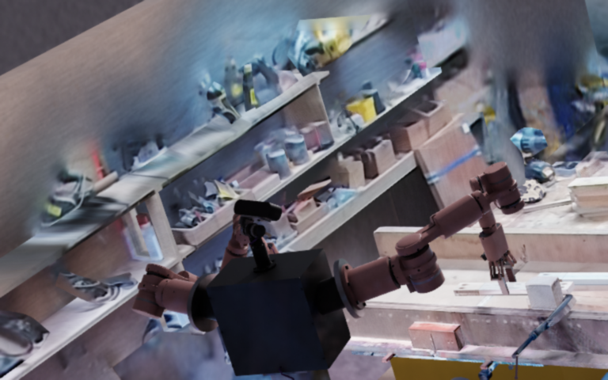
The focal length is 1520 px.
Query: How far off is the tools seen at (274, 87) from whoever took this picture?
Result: 6.01 m.
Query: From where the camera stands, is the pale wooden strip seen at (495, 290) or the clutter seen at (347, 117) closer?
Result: The pale wooden strip.
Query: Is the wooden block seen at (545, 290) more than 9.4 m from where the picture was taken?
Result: Nope.
